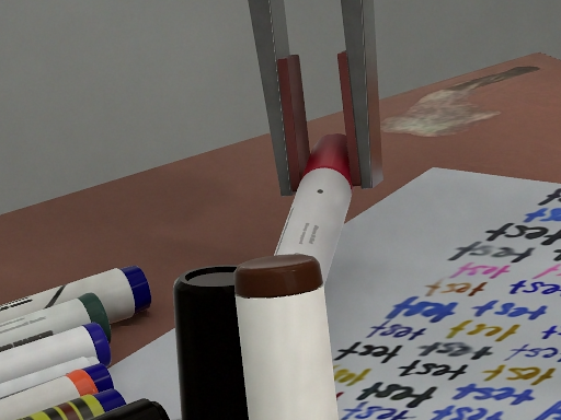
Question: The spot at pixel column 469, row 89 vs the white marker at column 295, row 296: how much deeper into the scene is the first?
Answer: 58.2 cm

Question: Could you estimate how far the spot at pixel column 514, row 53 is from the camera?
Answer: 158.3 cm

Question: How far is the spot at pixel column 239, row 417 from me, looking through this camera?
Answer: 47.4 cm

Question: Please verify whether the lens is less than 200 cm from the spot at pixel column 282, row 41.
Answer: yes

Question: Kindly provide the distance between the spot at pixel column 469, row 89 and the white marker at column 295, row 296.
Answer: 58.9 cm

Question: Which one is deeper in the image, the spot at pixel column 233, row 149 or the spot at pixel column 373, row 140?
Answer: the spot at pixel column 233, row 149

